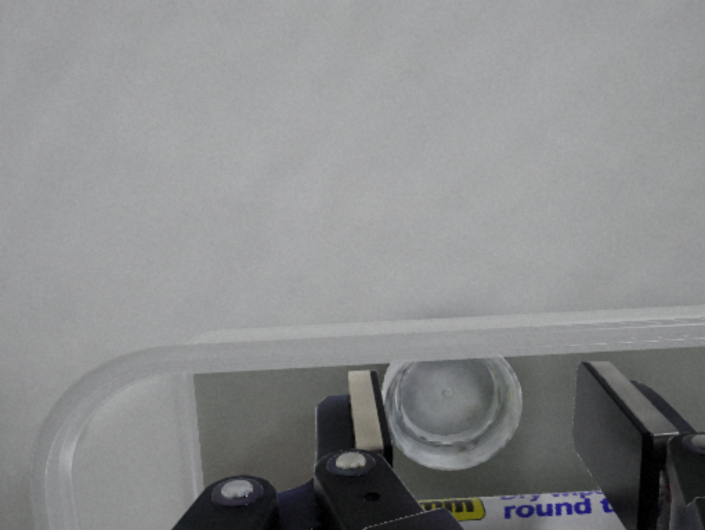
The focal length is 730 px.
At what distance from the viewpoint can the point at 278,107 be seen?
0.536 feet

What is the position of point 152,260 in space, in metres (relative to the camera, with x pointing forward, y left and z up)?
(0.171, 0.046, 0.001)

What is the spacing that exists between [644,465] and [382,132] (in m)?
0.087

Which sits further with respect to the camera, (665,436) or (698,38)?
(698,38)

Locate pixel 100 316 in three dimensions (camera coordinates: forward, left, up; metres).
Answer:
(0.173, 0.059, -0.012)

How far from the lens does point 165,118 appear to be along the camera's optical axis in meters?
0.163

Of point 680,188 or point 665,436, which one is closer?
point 665,436

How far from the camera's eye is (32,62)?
0.158 metres

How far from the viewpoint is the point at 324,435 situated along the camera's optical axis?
0.457ft

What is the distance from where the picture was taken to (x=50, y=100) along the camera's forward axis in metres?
0.161

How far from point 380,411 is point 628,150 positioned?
8.6cm

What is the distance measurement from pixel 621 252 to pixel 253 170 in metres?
0.089

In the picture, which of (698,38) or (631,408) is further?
(698,38)

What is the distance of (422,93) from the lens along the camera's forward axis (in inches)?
6.47

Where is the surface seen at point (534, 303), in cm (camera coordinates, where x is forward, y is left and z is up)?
(17.8, -4.4, -0.9)

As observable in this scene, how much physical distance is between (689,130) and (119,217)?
133mm

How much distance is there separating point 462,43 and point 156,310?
9.3cm

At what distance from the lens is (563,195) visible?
17.2cm

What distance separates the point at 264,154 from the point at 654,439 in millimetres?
99

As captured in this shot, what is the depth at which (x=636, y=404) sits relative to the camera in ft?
0.453

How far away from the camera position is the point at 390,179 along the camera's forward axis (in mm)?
169
